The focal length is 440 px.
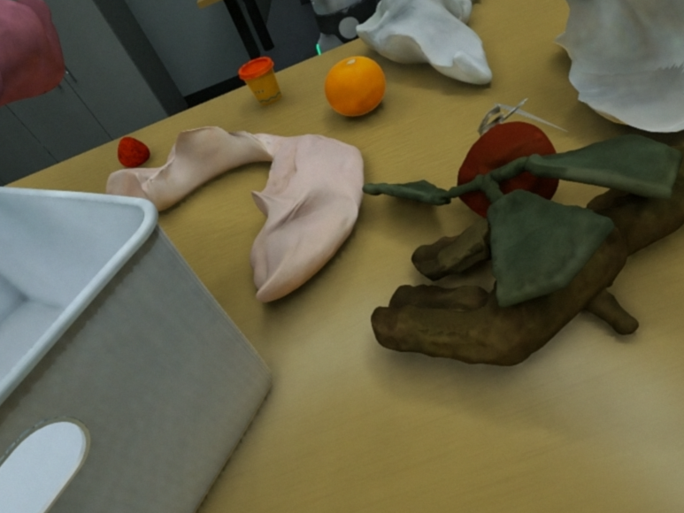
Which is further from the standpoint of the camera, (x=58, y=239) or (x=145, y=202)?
(x=58, y=239)

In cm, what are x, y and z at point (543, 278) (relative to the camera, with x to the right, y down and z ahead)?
(9.9, 1.0, 21.9)

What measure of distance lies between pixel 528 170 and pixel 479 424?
15.5cm

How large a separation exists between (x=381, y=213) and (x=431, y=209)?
4.5 centimetres

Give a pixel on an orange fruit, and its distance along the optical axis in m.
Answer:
[357, 93], 0.495 m

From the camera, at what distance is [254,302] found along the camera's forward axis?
0.375m

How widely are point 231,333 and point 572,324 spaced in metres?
0.209

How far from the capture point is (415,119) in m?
0.492

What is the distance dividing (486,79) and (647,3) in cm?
16.3

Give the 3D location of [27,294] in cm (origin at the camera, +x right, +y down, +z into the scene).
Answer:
(-33.9, 4.0, 47.5)

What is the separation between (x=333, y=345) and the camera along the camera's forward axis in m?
0.321

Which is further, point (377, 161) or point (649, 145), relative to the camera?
point (377, 161)

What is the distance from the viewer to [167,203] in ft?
1.682

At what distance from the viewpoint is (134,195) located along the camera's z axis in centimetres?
51.3

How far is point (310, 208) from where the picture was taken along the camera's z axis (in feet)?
1.279

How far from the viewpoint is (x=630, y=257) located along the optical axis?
293mm

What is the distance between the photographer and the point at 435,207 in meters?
0.385

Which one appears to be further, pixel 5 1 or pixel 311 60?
pixel 311 60

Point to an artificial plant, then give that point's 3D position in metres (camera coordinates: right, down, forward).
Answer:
(519, 187), at (0.121, -0.048, 0.301)

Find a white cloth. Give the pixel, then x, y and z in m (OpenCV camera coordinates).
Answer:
(399, 31), at (0.070, -0.275, 0.528)
